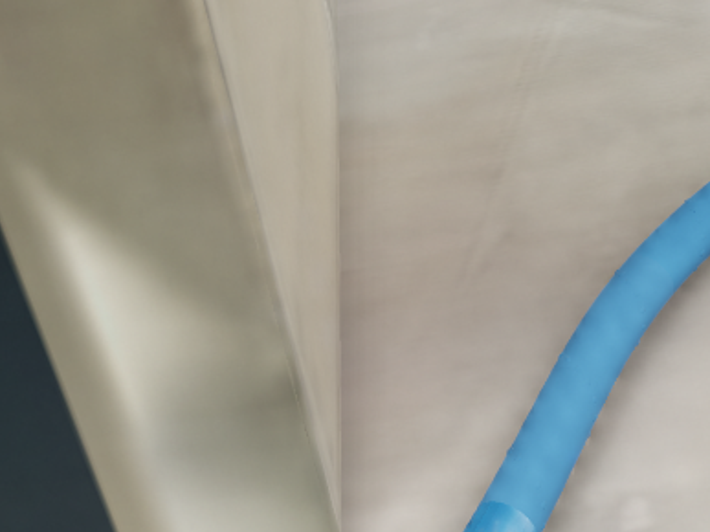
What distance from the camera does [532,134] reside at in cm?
37.8

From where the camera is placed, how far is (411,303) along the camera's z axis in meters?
0.334

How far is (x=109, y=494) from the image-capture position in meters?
0.267

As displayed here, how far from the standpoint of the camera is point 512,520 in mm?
262

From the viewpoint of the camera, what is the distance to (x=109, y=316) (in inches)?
9.64

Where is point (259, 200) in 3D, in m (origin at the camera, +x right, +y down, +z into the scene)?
(-0.015, -0.010, 0.242)

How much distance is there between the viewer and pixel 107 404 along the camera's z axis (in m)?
0.256

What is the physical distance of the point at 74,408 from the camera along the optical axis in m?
0.256

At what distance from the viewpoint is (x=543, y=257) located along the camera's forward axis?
0.338 m

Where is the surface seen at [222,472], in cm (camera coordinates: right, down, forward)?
(-2.3, 3.6, 26.5)

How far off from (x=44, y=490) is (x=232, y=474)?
0.032m

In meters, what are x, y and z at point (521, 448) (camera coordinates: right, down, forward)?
(0.031, 0.034, 0.275)

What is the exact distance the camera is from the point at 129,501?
0.269 metres
